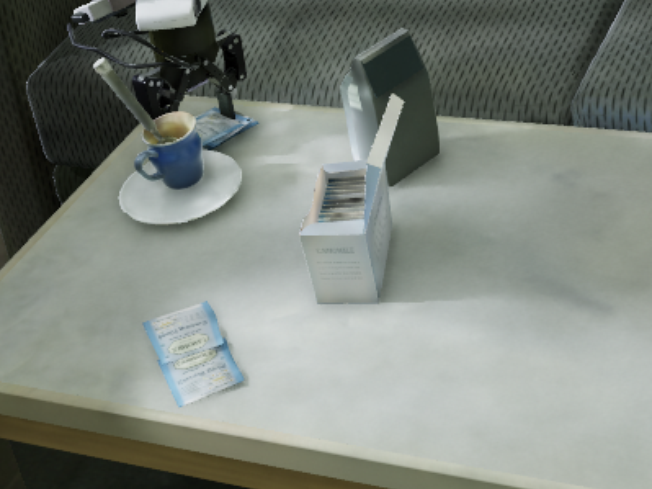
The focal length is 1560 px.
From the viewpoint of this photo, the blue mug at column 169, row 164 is 172 centimeters away.
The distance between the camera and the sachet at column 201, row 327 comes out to 154 centimeters.
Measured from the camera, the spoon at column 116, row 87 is 172 centimeters away.
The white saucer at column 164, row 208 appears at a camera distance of 173 centimeters.
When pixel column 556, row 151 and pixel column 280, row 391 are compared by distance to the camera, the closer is pixel column 280, row 391.
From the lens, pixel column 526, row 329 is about 146 centimeters away.
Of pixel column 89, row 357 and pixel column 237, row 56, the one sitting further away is pixel column 237, row 56.
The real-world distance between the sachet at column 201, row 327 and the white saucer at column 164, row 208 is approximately 23 centimeters.
